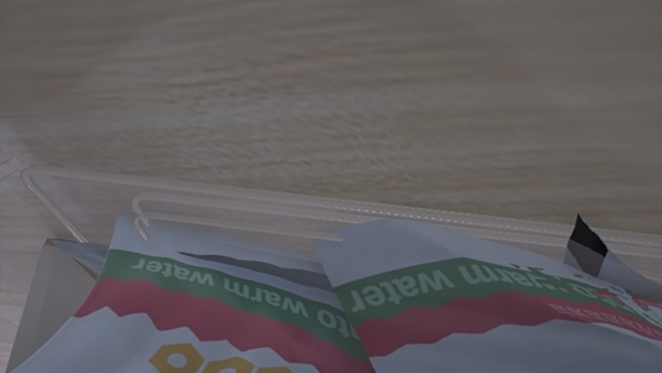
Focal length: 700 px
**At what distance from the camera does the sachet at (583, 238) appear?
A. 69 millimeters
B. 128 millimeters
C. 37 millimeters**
A

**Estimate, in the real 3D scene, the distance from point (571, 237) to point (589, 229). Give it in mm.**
2 millimeters.

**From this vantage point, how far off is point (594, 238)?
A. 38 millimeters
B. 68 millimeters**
B

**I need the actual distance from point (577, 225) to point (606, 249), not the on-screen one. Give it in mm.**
4 millimeters.

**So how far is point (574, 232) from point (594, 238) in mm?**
2 millimeters.

